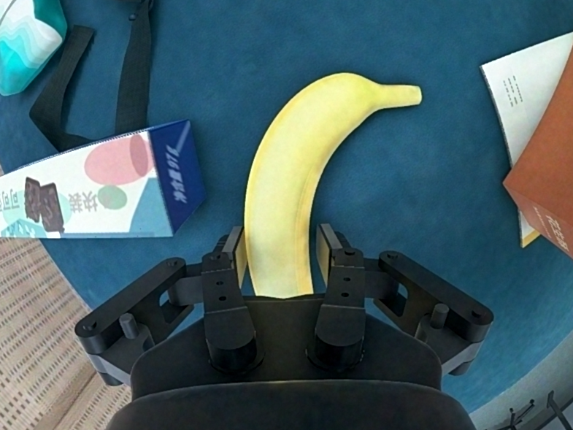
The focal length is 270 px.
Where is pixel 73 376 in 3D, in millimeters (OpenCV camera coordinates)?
(-505, 400, 408)

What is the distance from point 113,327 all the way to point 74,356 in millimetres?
685

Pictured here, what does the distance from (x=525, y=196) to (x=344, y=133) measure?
0.13 metres

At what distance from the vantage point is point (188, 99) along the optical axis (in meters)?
0.15

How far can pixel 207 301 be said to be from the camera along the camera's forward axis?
7.4 centimetres

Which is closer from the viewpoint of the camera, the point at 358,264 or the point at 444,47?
the point at 358,264

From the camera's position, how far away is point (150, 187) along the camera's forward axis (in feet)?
0.36

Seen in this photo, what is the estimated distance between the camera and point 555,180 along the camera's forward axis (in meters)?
0.10

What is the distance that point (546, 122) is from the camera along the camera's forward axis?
0.12 meters

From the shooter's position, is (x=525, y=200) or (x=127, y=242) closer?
(x=525, y=200)

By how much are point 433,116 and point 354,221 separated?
0.09 m

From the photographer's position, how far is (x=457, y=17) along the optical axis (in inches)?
4.62

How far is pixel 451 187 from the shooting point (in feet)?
0.50

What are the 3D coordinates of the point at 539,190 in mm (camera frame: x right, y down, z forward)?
(162, -12, 114)

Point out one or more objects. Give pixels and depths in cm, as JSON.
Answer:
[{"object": "black backpack", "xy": [133, 114], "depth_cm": 14.7}, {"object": "white notebook", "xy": [536, 65], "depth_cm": 11.5}, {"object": "biscuit box", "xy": [555, 192], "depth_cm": 10.3}, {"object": "yellow banana", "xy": [277, 228], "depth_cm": 13.0}, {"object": "snack box", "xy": [95, 183], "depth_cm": 11.2}]

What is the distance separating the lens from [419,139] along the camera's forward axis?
0.479 ft

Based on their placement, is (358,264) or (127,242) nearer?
(358,264)

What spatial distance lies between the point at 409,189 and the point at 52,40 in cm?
27.8
